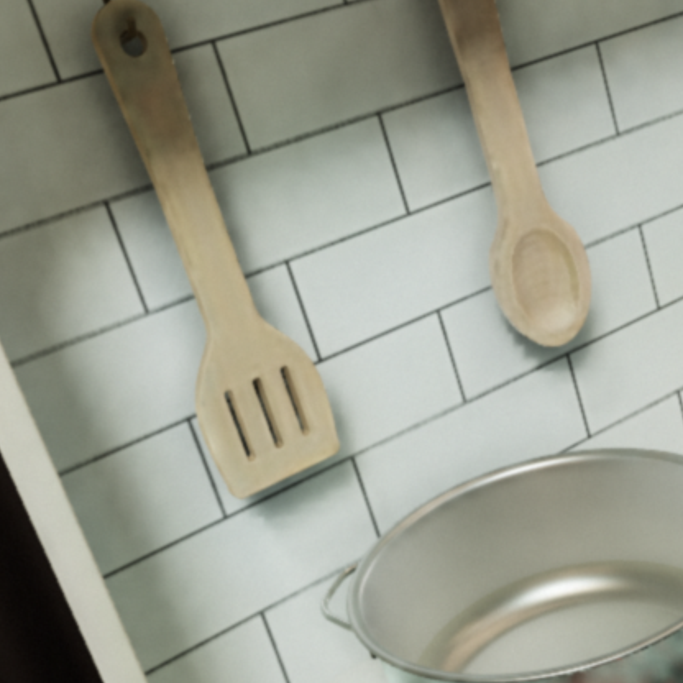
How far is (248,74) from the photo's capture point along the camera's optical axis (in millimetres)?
316

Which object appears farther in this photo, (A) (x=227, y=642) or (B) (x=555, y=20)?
(B) (x=555, y=20)

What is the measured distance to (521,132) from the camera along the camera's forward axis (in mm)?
330

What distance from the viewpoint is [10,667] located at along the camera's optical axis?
1.010 metres

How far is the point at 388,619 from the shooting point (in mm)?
307

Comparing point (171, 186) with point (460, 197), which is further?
point (460, 197)

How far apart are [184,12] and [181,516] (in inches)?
6.35

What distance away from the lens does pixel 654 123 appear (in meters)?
0.383

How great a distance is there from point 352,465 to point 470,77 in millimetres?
141

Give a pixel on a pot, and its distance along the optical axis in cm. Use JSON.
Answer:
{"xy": [624, 598], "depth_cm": 33.0}

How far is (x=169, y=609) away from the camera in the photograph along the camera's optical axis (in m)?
0.325

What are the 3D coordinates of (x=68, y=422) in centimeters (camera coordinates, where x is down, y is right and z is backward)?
(2.5, -8.4, -30.6)

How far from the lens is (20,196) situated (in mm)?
294

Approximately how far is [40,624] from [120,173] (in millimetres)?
867

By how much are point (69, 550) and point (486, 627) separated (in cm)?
16.1

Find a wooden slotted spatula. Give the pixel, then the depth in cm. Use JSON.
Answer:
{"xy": [248, 335], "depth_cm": 30.2}

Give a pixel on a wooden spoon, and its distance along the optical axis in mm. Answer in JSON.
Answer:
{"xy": [529, 255], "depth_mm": 343}

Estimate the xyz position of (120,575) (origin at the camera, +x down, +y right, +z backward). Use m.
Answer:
(0.075, -0.070, -0.318)

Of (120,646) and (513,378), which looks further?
(513,378)

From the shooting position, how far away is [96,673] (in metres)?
1.116
